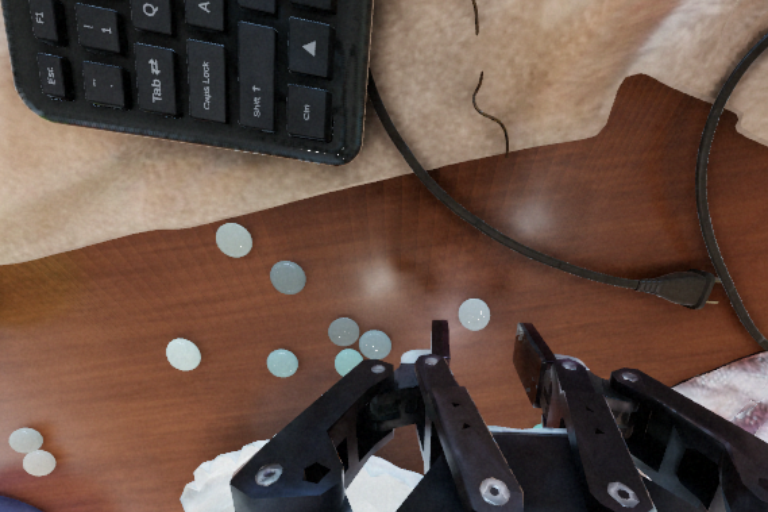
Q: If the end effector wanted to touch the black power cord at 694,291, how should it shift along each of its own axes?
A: right 12 cm, then up 2 cm, then forward 3 cm
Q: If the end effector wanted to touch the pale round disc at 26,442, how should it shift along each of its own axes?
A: left 29 cm, then down 9 cm, then forward 3 cm
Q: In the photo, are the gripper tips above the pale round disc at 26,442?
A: yes
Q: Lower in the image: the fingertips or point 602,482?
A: point 602,482
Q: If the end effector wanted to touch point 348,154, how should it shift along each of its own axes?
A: left 6 cm, then up 8 cm, then forward 2 cm
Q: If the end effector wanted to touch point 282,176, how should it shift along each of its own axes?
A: left 10 cm, then up 7 cm, then forward 4 cm
